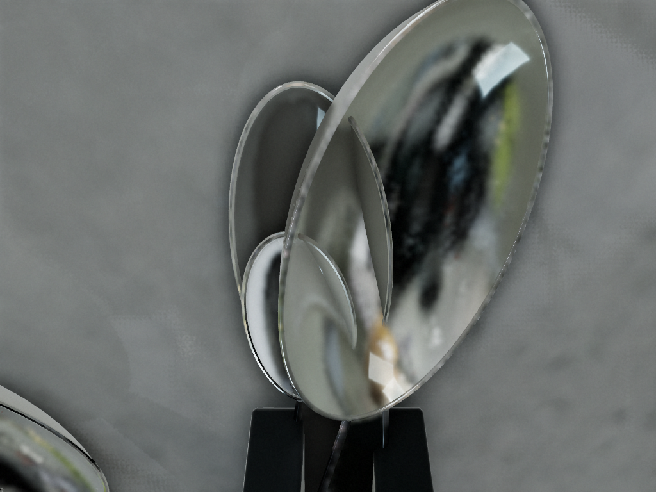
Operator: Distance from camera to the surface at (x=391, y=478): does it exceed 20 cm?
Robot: no
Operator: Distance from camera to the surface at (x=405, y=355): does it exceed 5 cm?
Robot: yes
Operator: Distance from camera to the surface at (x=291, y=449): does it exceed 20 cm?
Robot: no
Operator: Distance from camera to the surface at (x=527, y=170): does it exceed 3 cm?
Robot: yes
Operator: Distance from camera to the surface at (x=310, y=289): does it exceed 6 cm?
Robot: yes
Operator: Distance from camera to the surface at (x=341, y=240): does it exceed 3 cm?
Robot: yes
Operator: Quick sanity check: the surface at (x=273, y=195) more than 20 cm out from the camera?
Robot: no
